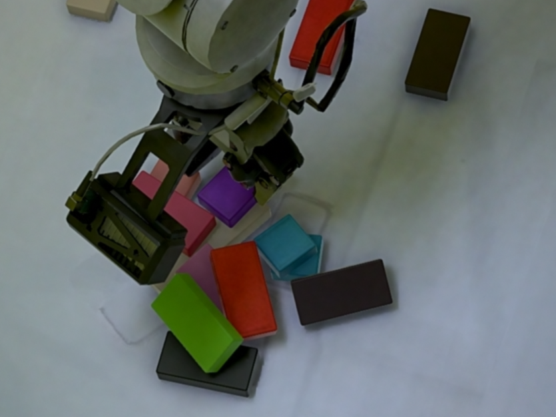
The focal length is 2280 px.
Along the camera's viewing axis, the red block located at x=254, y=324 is 142 cm out.
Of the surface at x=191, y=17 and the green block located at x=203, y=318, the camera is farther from the green block located at x=203, y=318.
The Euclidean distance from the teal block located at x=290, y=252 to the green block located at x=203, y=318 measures 7 cm.
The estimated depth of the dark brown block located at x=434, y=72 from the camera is 150 cm.
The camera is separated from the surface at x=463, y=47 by 151 cm.
